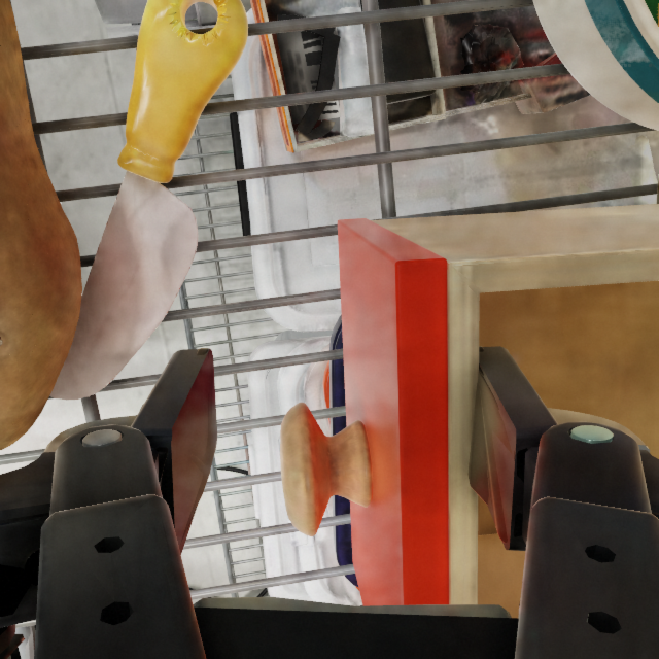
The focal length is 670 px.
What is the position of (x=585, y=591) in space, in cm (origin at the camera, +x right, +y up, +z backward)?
(2.1, -2.1, -5.4)

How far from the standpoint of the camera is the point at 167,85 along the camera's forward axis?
7.08 inches

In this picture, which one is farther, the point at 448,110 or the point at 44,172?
the point at 448,110

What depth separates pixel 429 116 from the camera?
1.824 ft

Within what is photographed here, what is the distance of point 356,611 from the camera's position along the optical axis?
0.061m

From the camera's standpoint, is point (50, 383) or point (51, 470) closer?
point (51, 470)

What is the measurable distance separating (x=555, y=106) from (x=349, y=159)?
423mm

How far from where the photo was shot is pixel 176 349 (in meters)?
0.957

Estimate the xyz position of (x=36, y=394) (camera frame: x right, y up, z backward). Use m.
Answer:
(-0.078, -0.018, -0.180)

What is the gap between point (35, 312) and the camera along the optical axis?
0.166 metres

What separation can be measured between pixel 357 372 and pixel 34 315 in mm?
82

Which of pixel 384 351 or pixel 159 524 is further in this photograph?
pixel 384 351

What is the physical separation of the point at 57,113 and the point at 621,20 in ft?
2.808

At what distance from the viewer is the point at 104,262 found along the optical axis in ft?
0.647

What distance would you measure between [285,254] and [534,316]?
0.435 metres

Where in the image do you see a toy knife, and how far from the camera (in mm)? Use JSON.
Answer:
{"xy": [186, 77], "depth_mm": 179}

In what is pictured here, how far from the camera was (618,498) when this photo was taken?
7.2cm

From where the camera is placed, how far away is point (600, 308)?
8.31 inches
